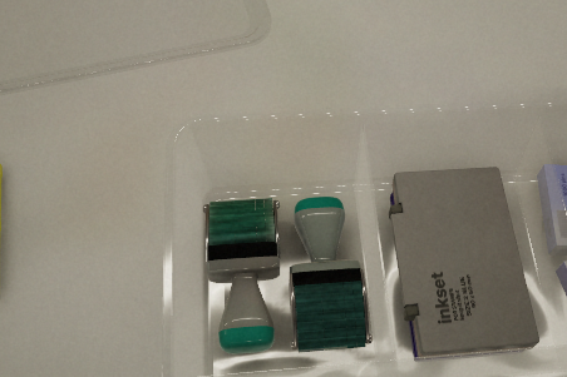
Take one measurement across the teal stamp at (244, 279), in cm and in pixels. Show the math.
Real size ≈ 7.9 cm
Endpoints: (241, 200), (247, 352)
Size in the image = √((247 - 241)² + (352 - 200)²) = 152 px
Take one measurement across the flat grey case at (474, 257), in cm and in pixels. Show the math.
Real size ≈ 6.4 cm
Endpoints: (397, 269), (519, 251)
Size in the image = √((519 - 397)² + (269 - 251)²) = 123 px
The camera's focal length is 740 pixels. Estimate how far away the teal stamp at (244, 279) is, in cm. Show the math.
Depth = focal length × real size / size in the image = 740 × 7.9 / 152 = 38.5 cm
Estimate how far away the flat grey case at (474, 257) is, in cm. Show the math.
Depth = focal length × real size / size in the image = 740 × 6.4 / 123 = 38.5 cm
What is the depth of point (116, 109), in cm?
43.6
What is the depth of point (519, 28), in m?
0.493
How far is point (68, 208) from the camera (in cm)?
40.2
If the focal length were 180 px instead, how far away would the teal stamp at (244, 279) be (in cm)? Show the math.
Depth = focal length × real size / size in the image = 180 × 7.9 / 152 = 9.4 cm
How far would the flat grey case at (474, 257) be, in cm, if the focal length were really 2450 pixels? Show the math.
Depth = focal length × real size / size in the image = 2450 × 6.4 / 123 = 127.5 cm
